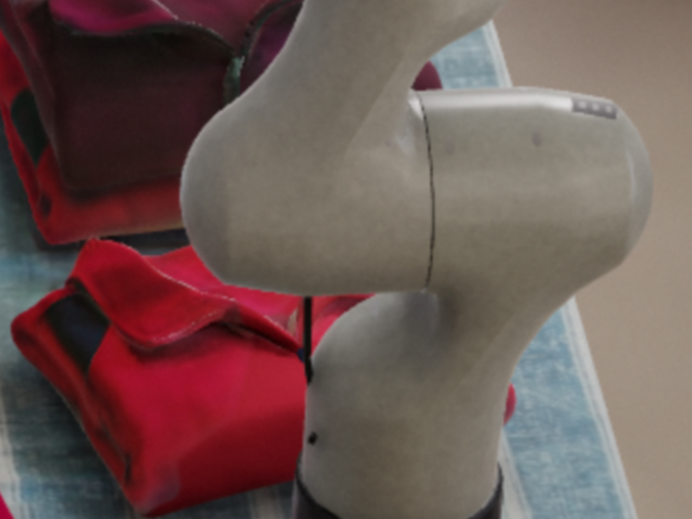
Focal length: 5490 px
**Tell me the distance from the viewpoint to point (286, 442). (Unit: feet)**
10.9 feet

**Which is farther out, point (312, 219) or point (44, 390)?**
Point (44, 390)

**What's the range from the camera to point (485, 316) (feet)?**
9.8 feet

